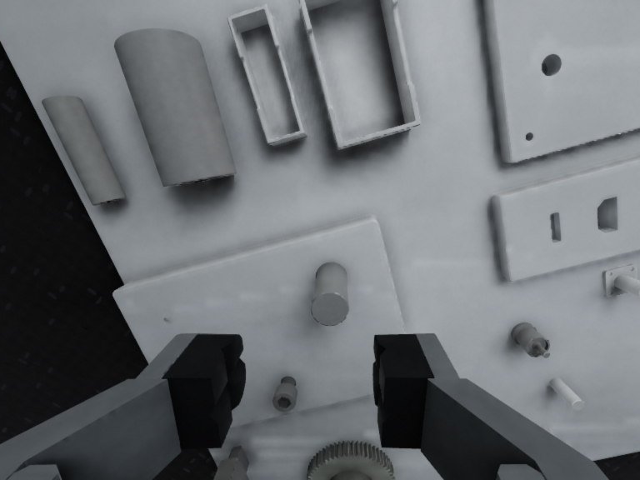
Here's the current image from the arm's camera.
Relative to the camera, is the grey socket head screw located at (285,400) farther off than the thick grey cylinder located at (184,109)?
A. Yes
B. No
A.
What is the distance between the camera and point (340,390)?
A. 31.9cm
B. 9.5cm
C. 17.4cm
C.
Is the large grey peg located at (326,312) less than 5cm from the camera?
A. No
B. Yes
A.
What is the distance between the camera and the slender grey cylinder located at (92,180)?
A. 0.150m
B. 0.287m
A.
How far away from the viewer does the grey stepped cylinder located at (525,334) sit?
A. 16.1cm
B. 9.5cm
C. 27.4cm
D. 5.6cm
A.
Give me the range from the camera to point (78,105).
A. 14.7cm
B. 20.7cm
A.
